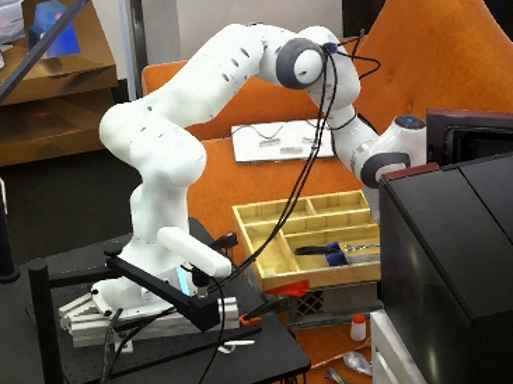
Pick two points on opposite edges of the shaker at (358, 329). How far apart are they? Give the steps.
Real size ≈ 6.2 cm
Endpoints: (358, 313), (358, 340)
Size in the image = 340 - 313 = 27 px
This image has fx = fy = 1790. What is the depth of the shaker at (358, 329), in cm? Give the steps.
Distance = focal length * real size / size in the image = 1790 * 6.2 / 27 = 411.0 cm
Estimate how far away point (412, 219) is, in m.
2.77
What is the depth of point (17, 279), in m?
3.79
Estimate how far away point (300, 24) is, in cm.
495.4
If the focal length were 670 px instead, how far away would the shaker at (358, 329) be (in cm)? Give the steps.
Distance = focal length * real size / size in the image = 670 * 6.2 / 27 = 153.9 cm
